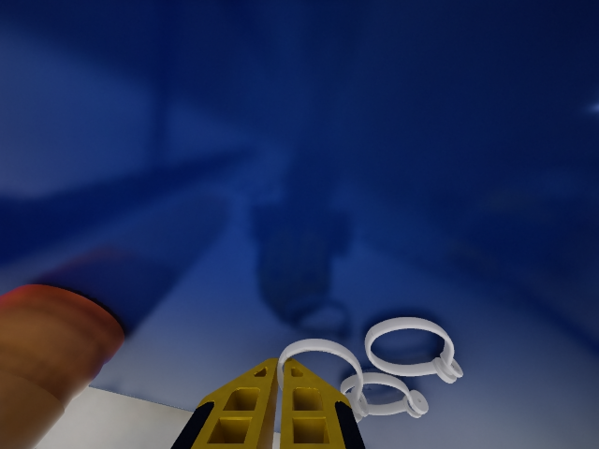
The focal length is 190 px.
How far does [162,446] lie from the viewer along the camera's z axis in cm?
14.7

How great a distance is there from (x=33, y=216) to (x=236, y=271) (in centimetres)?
9.0

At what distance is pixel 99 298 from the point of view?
10.5 centimetres

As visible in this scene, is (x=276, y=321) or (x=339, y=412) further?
(x=276, y=321)

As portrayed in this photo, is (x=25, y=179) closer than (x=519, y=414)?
Yes

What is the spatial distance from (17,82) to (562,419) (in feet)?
1.15

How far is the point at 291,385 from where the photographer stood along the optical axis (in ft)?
0.26

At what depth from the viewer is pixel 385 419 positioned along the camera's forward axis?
154 mm

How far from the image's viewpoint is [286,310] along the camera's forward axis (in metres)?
0.10

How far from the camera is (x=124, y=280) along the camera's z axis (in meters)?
0.10

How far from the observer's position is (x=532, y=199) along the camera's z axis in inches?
2.70

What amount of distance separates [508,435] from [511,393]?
7.3 cm

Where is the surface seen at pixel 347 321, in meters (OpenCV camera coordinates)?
(0.026, 0.053, 0.103)

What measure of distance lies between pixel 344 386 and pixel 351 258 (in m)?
0.10

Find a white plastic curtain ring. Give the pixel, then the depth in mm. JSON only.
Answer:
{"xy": [311, 344], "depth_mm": 90}

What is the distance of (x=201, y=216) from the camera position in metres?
0.08

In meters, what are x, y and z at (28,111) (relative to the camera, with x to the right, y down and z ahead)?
(-0.091, -0.038, 0.064)
